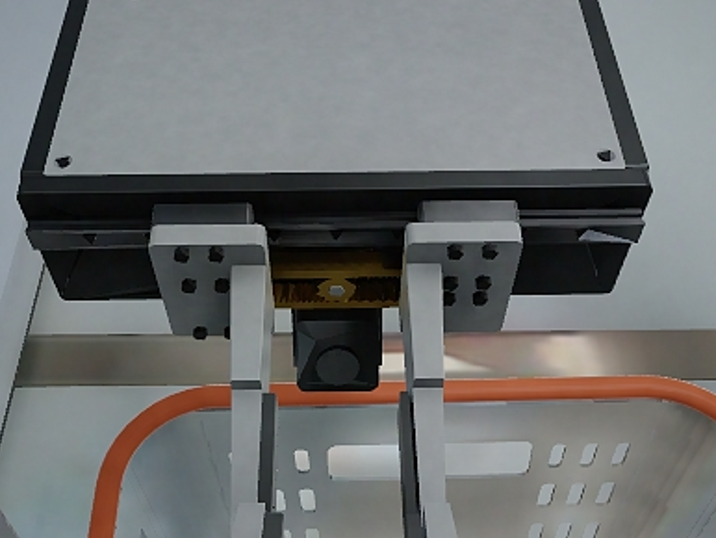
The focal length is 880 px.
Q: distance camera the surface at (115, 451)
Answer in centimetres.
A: Somewhere near 42.8 cm.
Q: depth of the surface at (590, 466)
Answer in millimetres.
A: Roughly 487 mm from the viewpoint.
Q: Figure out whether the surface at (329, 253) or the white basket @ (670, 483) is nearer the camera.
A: That would be the surface at (329, 253).
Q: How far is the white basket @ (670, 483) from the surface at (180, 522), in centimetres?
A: About 27.4 cm.
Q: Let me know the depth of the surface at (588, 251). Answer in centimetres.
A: Close to 23.0 cm.
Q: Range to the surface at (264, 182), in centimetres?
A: Roughly 21.0 cm from the viewpoint.
